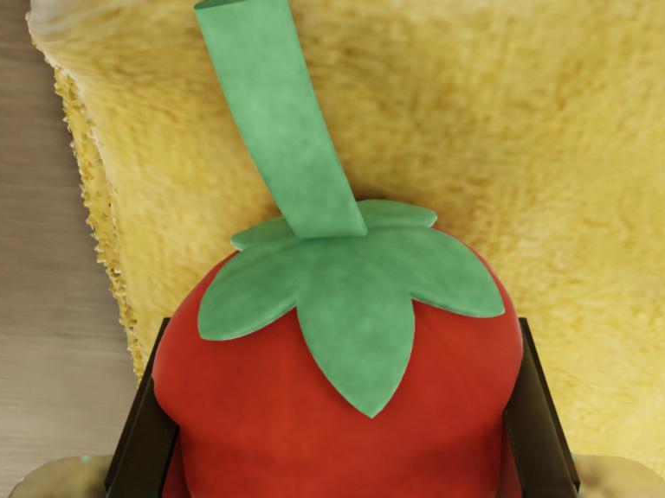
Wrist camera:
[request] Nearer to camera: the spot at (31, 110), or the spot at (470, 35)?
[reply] The spot at (470, 35)
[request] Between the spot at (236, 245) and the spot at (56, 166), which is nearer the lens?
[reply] The spot at (236, 245)
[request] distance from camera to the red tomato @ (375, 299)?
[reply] 8.9 cm
